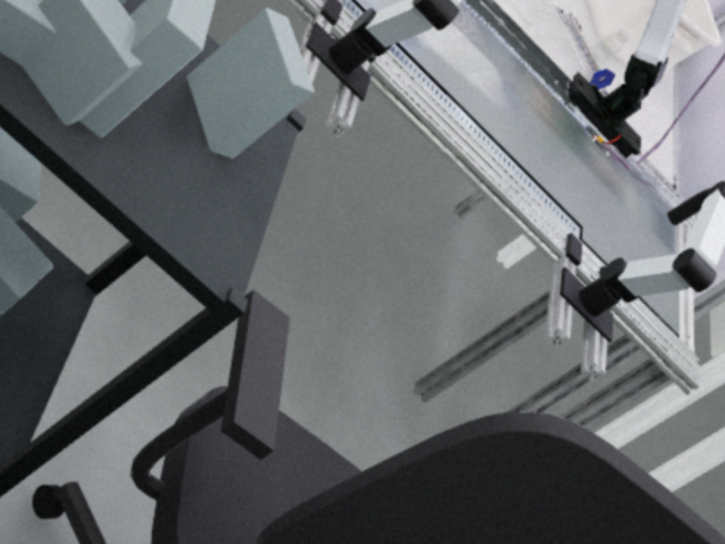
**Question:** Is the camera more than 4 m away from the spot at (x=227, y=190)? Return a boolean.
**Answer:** False

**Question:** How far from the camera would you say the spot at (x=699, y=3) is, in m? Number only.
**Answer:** 4.04

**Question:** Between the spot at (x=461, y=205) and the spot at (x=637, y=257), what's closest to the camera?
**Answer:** spot at (x=637, y=257)

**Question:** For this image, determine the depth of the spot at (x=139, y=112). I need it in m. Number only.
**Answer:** 2.03

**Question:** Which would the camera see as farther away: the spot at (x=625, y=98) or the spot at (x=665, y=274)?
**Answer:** spot at (x=625, y=98)

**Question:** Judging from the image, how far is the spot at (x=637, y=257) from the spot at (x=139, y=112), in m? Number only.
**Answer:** 1.57

